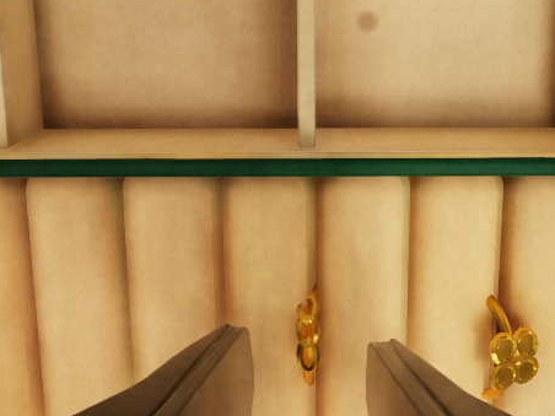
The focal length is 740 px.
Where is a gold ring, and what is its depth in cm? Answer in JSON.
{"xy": [311, 330], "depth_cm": 12.2}
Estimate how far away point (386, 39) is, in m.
0.132
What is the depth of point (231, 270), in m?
0.122
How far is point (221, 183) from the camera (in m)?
0.122
